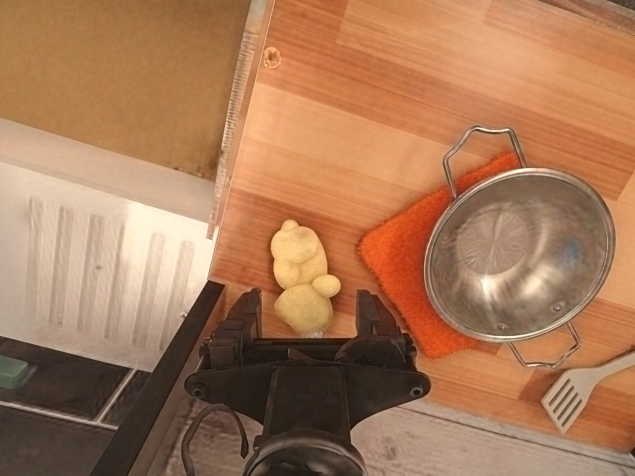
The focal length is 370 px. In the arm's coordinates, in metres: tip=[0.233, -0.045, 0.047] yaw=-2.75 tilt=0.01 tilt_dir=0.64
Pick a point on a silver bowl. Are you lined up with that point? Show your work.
Silver bowl: pixel (523, 239)
Where the gripper would land: (309, 298)
Offset right in the image ≈ 0.124 m
Offset up in the image ≈ 0.034 m
Image right, in the arm's axes = (cos(yaw), sin(yaw)) = (cos(-2.75), sin(-2.75)) = (-0.924, -0.382)
Image up, in the arm's axes = (-sin(yaw), cos(yaw)) = (0.382, -0.924)
Move = offset right · image right + offset up · image up = 0.124 · (-0.924, -0.382) + 0.034 · (0.382, -0.924) = (-0.102, -0.079) m
New position = tip + move = (0.233, -0.045) + (-0.102, -0.079) = (0.131, -0.124) m
Length of the move = √((-0.102)² + (-0.079)²) = 0.129 m
Lined up (within 0.02 m)? 0.129 ≥ 0.02, so no
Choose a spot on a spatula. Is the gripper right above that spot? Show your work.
Spatula: pixel (590, 377)
Where the gripper would land: (309, 298)
Offset right in the image ≈ 0.189 m
Offset up in the image ≈ -0.066 m
Image right, in the arm's axes = (cos(yaw), sin(yaw)) = (cos(-2.75), sin(-2.75)) = (-0.924, -0.382)
Image up, in the arm's axes = (-sin(yaw), cos(yaw)) = (0.382, -0.924)
Move = offset right · image right + offset up · image up = 0.189 · (-0.924, -0.382) + (-0.066) · (0.382, -0.924) = (-0.200, -0.011) m
New position = tip + move = (0.233, -0.045) + (-0.200, -0.011) = (0.033, -0.056) m
Length of the move = √((-0.200)² + (-0.011)²) = 0.200 m
Lined up (within 0.02 m)? 0.200 ≥ 0.02, so no
